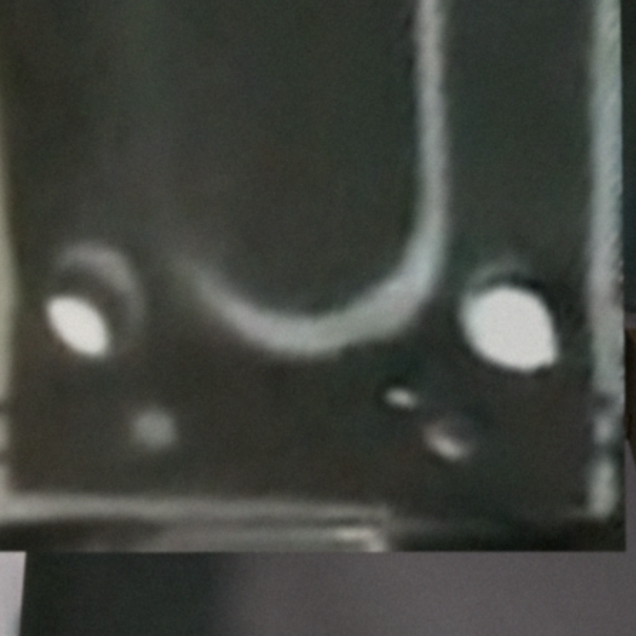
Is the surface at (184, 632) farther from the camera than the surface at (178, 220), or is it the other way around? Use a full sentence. Measured from the camera, the farther of the surface at (184, 632) and the surface at (178, 220) is the surface at (184, 632).
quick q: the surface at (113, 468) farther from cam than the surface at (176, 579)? No.
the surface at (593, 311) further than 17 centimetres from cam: No.
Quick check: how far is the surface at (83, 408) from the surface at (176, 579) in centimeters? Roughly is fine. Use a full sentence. The actual distance between the surface at (83, 408) and the surface at (176, 579) is close to 8 centimetres.
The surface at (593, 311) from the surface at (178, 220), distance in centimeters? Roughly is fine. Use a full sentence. Between the surface at (593, 311) and the surface at (178, 220), the distance is 5 centimetres.
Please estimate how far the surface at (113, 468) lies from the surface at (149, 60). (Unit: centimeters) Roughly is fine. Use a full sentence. Going straight from the surface at (113, 468) to the surface at (149, 60) covers 4 centimetres.
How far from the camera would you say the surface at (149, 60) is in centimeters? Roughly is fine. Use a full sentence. Judging by eye, the surface at (149, 60) is 10 centimetres from the camera.
